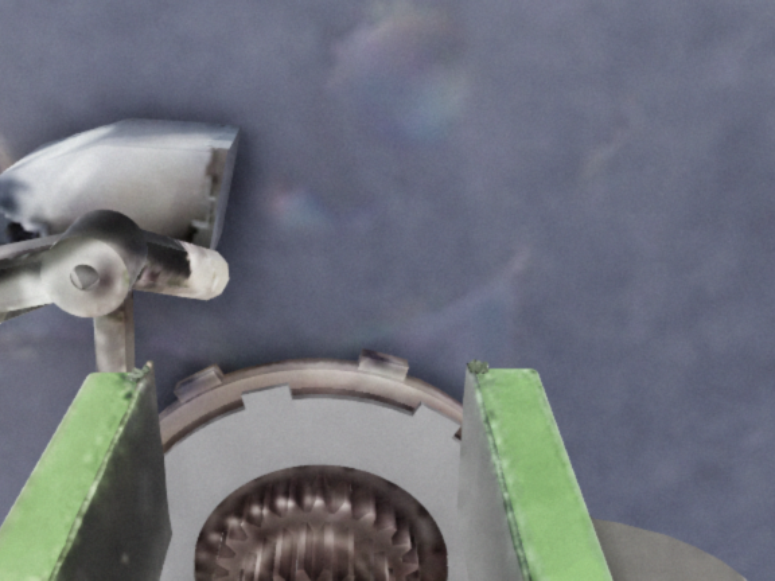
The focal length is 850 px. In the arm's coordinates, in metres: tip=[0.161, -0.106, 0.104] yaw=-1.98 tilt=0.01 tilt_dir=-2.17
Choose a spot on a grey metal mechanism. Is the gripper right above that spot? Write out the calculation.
Grey metal mechanism: at (85, 221)
Where the gripper would land: (326, 214)
Offset right in the picture: about -0.033 m
Offset up in the picture: about 0.018 m
Picture right, in the arm's axes = (cos(yaw), sin(yaw)) = (cos(-1.98), sin(-1.98)) = (-0.398, -0.917)
Picture up, in the arm's axes = (-sin(yaw), cos(yaw)) = (0.917, -0.398)
Move = offset right * picture right + offset up * picture up = -0.033 * (-0.398, -0.917) + 0.018 * (0.917, -0.398) = (0.030, 0.023) m
New position = tip + move = (0.161, -0.106) + (0.030, 0.023) = (0.191, -0.083) m
Distance to move = sqrt(0.030^2 + 0.023^2) = 0.038 m
Lined up (within 0.02 m)? 0.038 >= 0.02, so no
